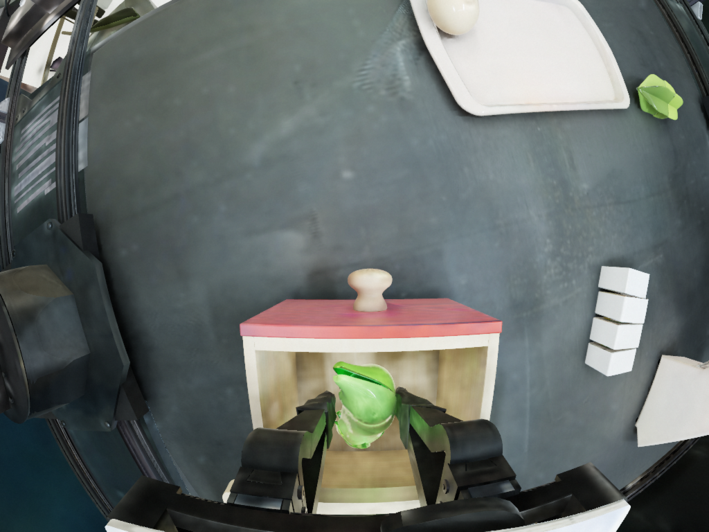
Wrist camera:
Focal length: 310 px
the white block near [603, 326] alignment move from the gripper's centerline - 21.0 centimetres right and 2.0 centimetres up
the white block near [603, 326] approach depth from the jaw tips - 4.4 centimetres
